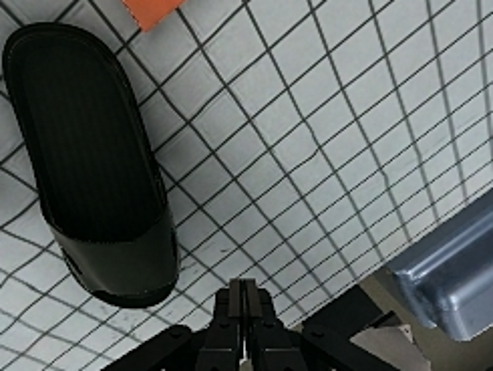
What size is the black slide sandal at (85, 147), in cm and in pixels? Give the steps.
Actual size ≈ 27.3 cm
Edge pixels: (44, 22), (139, 308)
Size in pixels = √((139 − 44)² + (308 − 22)²) = 301 px
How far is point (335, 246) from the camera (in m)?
0.418
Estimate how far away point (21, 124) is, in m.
0.222
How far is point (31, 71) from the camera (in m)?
0.213
